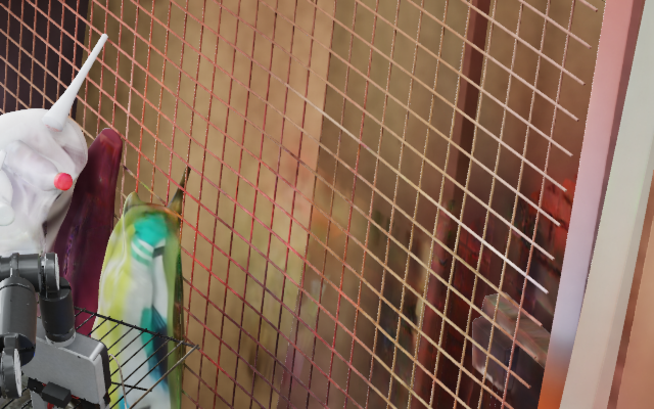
[request] Give me the depth of the spot at pixel (x=544, y=2). Give it in metres.
[reply] Roughly 4.27 metres
[request] Which of the two, the spot at pixel (x=237, y=59) or the spot at pixel (x=73, y=407), is further from the camera?
[reply] The spot at pixel (x=237, y=59)
[request] What is the true 3D distance from the spot at pixel (x=237, y=59) to the spot at pixel (x=80, y=224), in metres?
[reply] Roughly 0.73 metres
[request] How far does the spot at pixel (x=408, y=298) lie from the point of view of this shot, in metres?
[reply] Roughly 4.87 metres
[request] How far is the spot at pixel (x=411, y=298) from me, looking through this camera, in metres?
[reply] Roughly 4.86 metres
[request] Quick one: depth of the spot at pixel (x=557, y=174), in metres?
[reply] Roughly 4.31 metres
[request] In this picture, how far from the camera is the spot at pixel (x=80, y=224), in metres?
[reply] Roughly 4.60 metres
